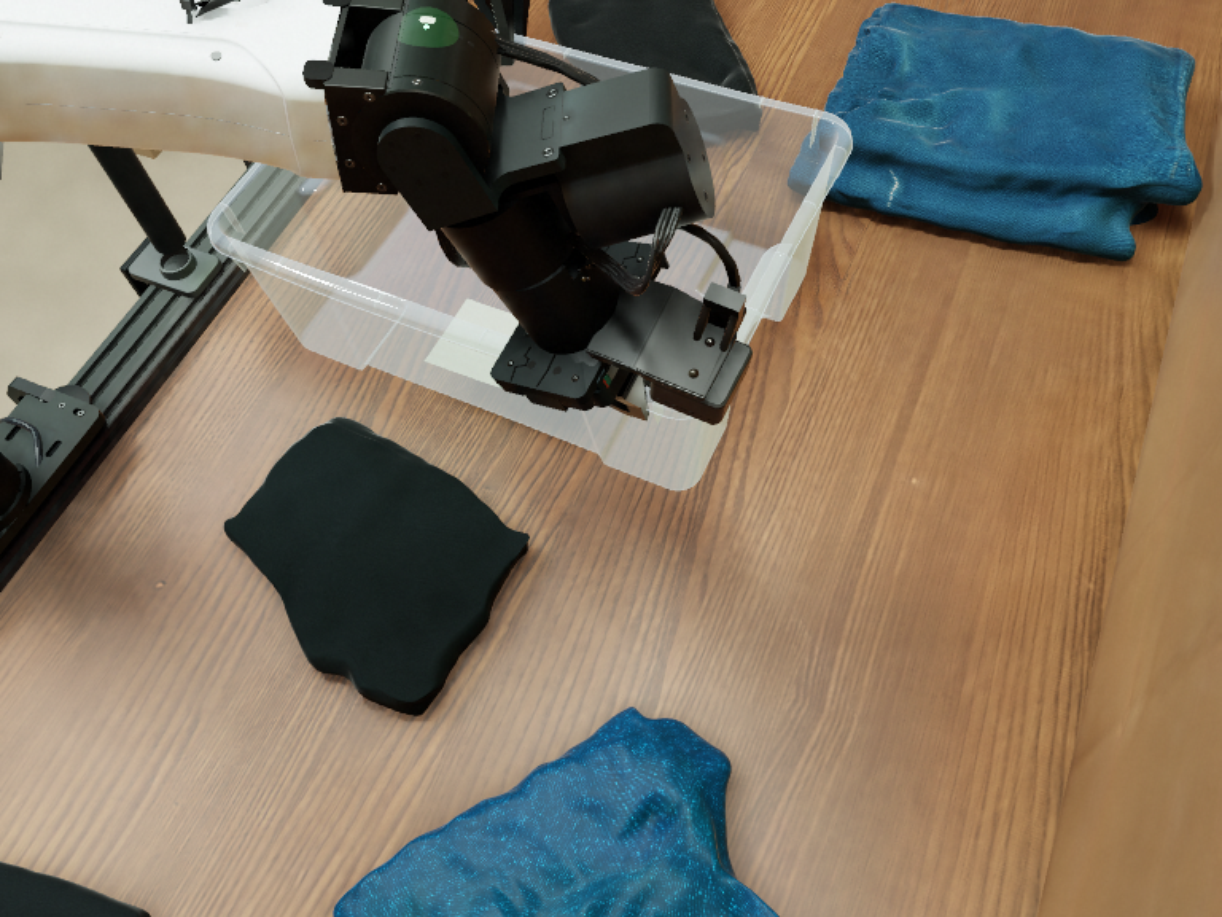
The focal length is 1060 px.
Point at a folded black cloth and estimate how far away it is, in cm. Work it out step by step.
Position in the image: (358, 505)
Edges: (302, 649), (431, 464)
Apparent span = √((431 − 302)² + (649 − 464)²) = 226 px
Actual span ≈ 16.0 cm
Distance from the camera = focal length × actual span ÷ apparent span = 1060 × 16.0 ÷ 226 = 75.0 cm
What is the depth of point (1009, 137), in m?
0.875
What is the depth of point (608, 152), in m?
0.460
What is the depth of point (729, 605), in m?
0.735
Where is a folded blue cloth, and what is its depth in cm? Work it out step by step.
Position in the image: (1093, 152)
Edges: (827, 101), (1194, 160)
Apparent span = √((1194 − 827)² + (160 − 101)²) = 372 px
Actual span ≈ 29.2 cm
Distance from the camera = focal length × actual span ÷ apparent span = 1060 × 29.2 ÷ 372 = 83.2 cm
